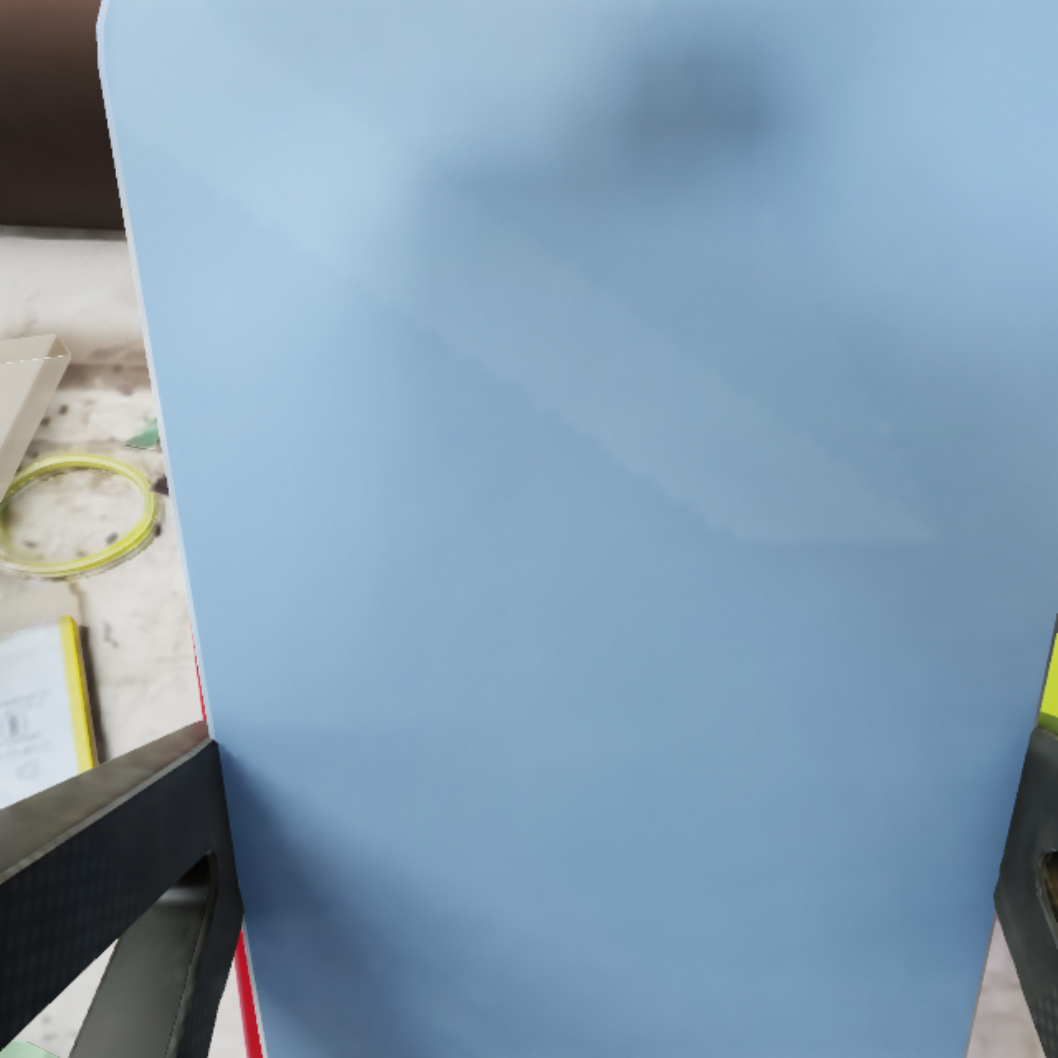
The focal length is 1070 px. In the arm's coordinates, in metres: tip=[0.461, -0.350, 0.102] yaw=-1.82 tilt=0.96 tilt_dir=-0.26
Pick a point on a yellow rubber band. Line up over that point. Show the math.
Yellow rubber band: at (151, 498)
Going straight down, the gripper lands at: (596, 837)
Error right in the image ≈ -0.099 m
Error up in the image ≈ 0.105 m
Image right, in the arm's axes = (cos(yaw), sin(yaw)) = (cos(-1.82), sin(-1.82)) = (-0.247, -0.969)
Image up, in the arm's axes = (-sin(yaw), cos(yaw)) = (0.969, -0.247)
Move = error right × image right + error up × image up = -0.099 × (-0.247, -0.969) + 0.105 × (0.969, -0.247) = (0.126, 0.070) m
New position = tip + move = (0.461, -0.350) + (0.126, 0.070) = (0.587, -0.280) m
Length of the move = √(0.126² + 0.070²) = 0.144 m
Already lined up (within 0.02 m)? 0.144 ≥ 0.02, so no
